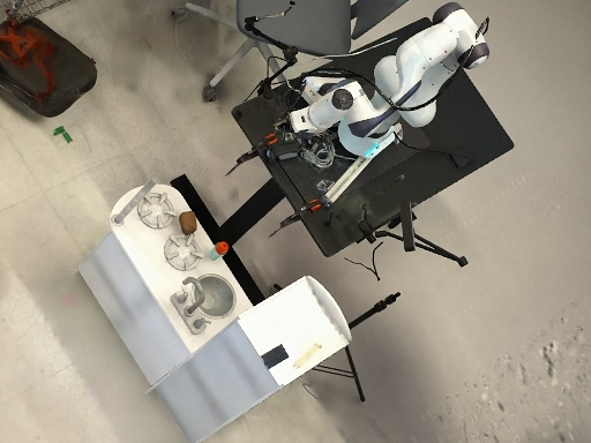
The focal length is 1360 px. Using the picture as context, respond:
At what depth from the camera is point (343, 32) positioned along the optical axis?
5.299 metres

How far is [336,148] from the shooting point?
468.9 centimetres

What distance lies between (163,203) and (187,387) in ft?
2.070

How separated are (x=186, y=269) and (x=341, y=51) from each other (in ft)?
3.926

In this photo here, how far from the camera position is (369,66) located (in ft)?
16.123

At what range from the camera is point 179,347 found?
4.551 meters

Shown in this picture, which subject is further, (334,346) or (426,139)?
(426,139)

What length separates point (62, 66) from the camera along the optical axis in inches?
198.41

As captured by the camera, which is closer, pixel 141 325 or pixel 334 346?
pixel 334 346

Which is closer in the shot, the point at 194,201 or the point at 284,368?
the point at 284,368

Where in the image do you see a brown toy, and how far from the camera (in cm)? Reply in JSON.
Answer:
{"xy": [186, 228], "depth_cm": 460.3}

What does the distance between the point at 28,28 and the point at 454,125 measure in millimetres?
1623

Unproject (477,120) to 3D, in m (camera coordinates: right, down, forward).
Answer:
(0.673, -0.374, 5.046)

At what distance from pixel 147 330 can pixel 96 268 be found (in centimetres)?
29.4

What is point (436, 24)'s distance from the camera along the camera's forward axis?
13.404 ft

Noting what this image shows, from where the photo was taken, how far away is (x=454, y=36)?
4.070 meters

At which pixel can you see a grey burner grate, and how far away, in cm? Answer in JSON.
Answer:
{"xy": [158, 216], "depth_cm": 461.2}

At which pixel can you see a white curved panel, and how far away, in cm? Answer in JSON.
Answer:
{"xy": [327, 297], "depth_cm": 431.0}

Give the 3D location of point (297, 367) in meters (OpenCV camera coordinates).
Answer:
(0.005, 0.451, 4.208)

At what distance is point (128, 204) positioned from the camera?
14.559 ft
